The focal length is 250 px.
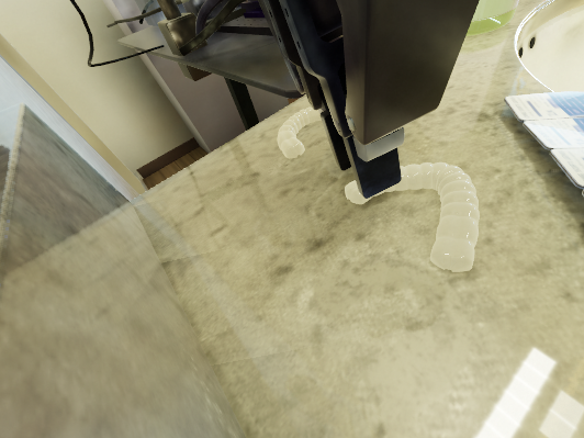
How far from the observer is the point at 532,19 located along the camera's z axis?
0.824 ft

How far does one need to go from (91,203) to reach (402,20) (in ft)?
0.448

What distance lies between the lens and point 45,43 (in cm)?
135.9

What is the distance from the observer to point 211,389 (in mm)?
87

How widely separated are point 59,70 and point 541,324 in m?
2.063

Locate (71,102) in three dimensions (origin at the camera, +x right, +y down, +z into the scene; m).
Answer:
(-1.246, -0.660, 1.517)

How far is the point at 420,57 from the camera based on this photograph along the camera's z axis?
5.7cm

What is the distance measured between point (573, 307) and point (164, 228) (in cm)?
20.4

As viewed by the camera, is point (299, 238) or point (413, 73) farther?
point (299, 238)

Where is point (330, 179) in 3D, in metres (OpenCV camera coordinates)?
(0.026, -0.025, 0.158)

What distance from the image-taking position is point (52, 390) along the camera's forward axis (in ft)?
0.134

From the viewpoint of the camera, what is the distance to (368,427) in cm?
7.6

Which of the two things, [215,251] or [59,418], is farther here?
[215,251]

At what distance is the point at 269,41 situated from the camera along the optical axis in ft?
1.472

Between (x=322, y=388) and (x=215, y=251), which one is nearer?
(x=322, y=388)

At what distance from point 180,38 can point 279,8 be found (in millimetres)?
545

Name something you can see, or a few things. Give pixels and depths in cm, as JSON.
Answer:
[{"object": "dental retainer", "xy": [453, 180], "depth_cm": 11.9}]

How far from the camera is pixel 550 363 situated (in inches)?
2.88
